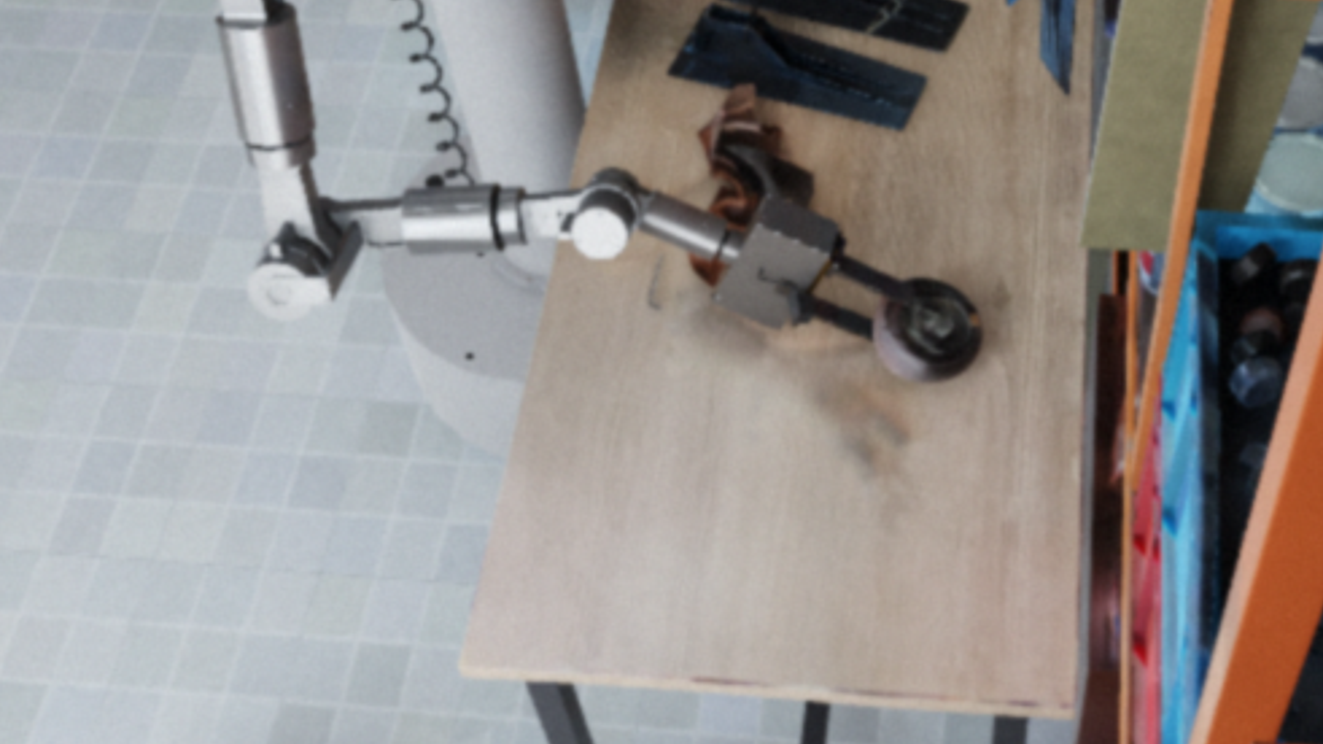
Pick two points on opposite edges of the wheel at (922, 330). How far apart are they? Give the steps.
Actual span: about 11.9 cm
Endpoints: (873, 330), (983, 330)
Span in the image = 983 - 873 = 110 px
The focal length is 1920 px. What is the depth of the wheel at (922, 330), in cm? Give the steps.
Depth = focal length * actual span / span in the image = 1920 * 11.9 / 110 = 207.7 cm
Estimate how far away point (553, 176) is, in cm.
256.6
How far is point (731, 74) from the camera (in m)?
2.325
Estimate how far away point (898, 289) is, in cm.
201.2
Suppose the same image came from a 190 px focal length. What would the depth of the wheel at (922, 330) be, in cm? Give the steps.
Depth = focal length * actual span / span in the image = 190 * 11.9 / 110 = 20.6 cm
